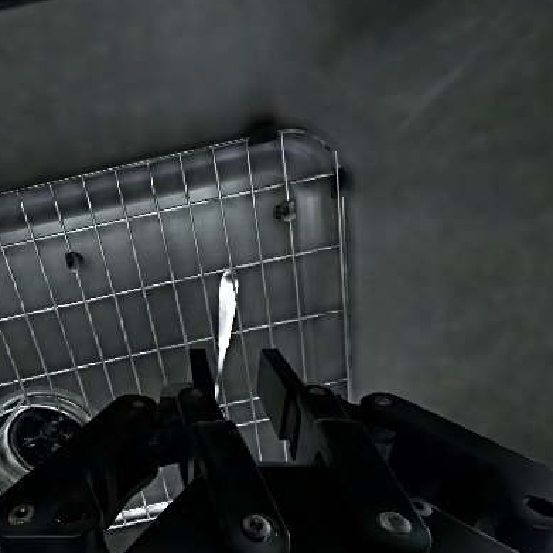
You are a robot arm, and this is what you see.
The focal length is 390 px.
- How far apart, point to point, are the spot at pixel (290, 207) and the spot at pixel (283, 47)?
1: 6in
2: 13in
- 1
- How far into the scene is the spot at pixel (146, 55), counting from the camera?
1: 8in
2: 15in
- 1
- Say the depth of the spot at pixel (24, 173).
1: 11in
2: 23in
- 1
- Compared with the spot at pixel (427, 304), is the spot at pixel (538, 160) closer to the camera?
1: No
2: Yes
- 2
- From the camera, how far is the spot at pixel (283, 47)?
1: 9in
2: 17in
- 1
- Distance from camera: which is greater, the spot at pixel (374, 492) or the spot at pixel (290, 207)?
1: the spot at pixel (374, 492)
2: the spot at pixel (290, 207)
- 2
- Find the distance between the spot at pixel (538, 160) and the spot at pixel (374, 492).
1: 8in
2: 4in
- 1
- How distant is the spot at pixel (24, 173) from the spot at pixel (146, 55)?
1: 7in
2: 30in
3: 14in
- 1
